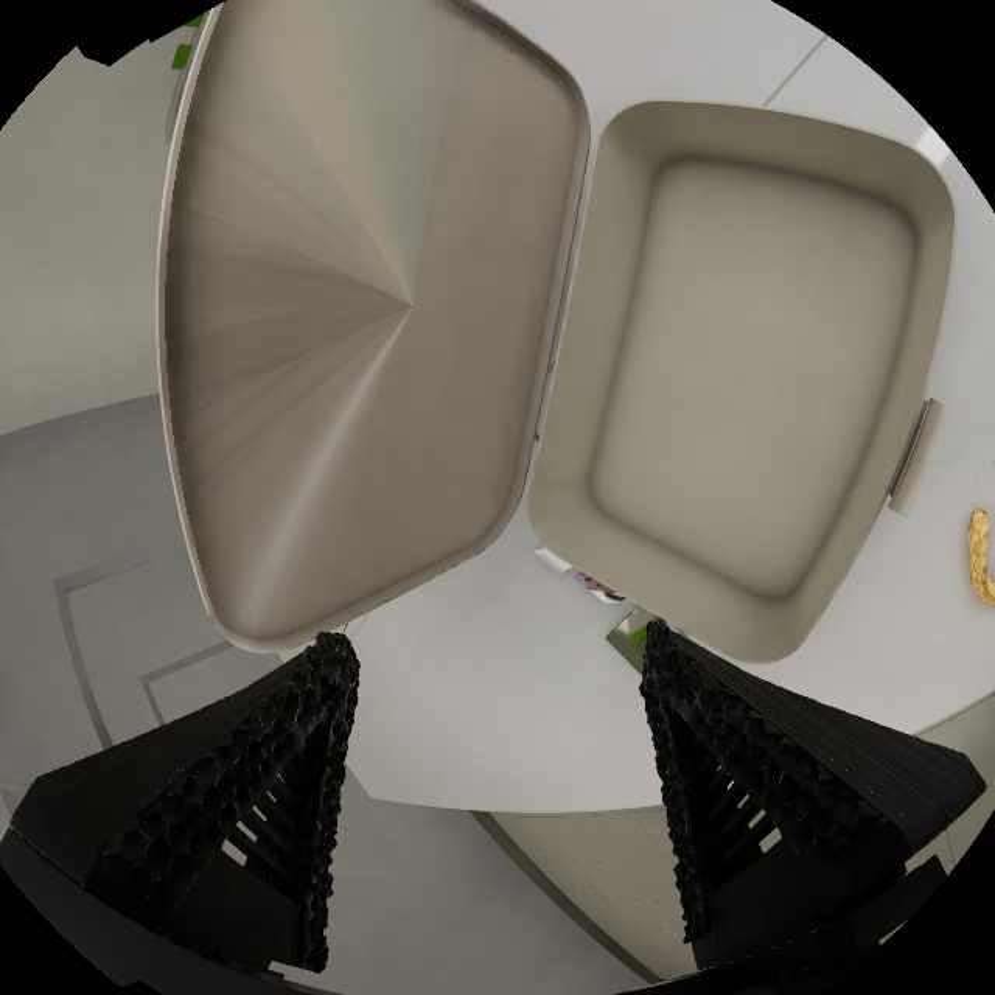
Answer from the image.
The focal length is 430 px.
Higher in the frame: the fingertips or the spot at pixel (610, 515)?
In the frame, the spot at pixel (610, 515) appears higher than the fingertips.
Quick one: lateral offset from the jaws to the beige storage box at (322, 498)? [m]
0.070 m left, roughly.
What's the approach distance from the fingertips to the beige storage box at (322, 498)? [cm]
Still 7.9 cm.
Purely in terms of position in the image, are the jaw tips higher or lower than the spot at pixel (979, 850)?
In the image, the jaw tips appear higher than the spot at pixel (979, 850).
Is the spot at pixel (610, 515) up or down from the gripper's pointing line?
It's down in the gripper's frame.
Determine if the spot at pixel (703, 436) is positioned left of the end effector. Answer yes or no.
No
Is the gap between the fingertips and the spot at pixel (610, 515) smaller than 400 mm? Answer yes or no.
Yes
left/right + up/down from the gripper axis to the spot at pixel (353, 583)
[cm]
It's 6.9 cm left and 4.7 cm down.
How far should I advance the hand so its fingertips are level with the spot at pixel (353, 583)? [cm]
9.4 cm from the fingertips.
